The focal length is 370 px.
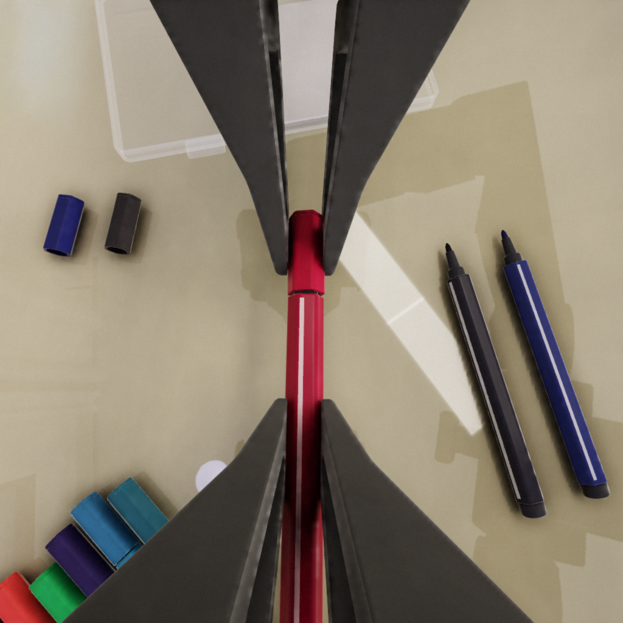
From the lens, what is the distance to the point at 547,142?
7.51 inches

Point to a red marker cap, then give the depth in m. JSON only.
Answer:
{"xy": [299, 245], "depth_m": 0.112}

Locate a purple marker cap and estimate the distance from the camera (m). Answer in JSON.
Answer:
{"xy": [70, 556], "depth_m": 0.136}

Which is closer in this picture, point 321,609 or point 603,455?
point 321,609

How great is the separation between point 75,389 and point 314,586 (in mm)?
128

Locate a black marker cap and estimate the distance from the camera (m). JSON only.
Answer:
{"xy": [125, 234], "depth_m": 0.164}

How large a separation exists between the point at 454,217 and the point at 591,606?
0.173m

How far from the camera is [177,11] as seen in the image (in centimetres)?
6.2

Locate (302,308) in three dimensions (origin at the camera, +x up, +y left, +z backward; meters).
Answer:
(0.001, 0.003, -0.107)

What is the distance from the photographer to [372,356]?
6.50 inches

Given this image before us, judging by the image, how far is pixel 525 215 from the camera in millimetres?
182

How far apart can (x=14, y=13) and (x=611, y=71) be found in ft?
1.072

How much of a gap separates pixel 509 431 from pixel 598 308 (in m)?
0.078

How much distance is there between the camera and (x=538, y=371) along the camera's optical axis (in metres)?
0.166

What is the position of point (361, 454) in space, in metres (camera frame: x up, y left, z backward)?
(-0.028, -0.010, -0.072)

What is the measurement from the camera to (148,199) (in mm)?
178

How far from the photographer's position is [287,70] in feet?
0.631

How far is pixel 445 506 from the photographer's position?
153 millimetres

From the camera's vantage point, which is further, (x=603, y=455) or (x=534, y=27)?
(x=534, y=27)

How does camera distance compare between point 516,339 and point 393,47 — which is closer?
point 393,47

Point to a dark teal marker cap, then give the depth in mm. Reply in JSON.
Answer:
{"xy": [130, 501], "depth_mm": 140}

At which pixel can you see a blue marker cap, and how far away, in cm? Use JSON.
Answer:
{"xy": [93, 520], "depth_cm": 13.8}
